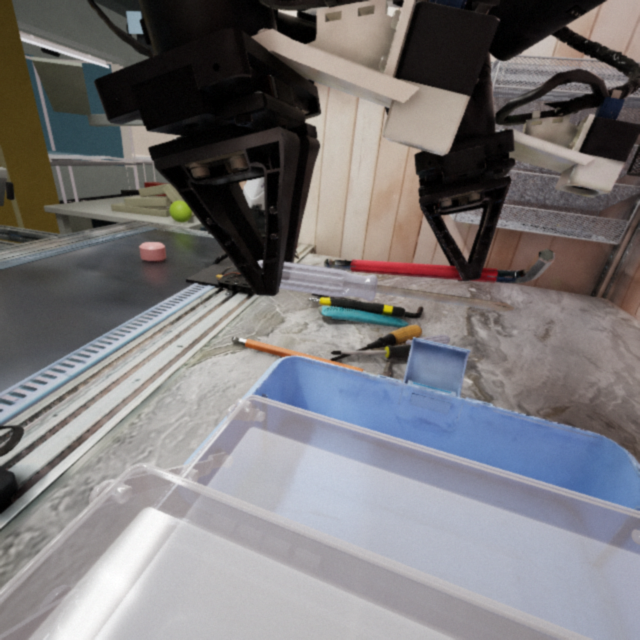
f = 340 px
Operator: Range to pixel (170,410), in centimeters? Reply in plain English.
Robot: The depth is 33.5 cm.
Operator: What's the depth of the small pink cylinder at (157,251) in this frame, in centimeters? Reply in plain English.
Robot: Roughly 71.6 cm from the viewpoint.
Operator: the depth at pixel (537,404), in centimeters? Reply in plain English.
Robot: The camera is 39.3 cm from pixel (537,404).
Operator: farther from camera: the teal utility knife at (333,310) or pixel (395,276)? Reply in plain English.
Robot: That's pixel (395,276).
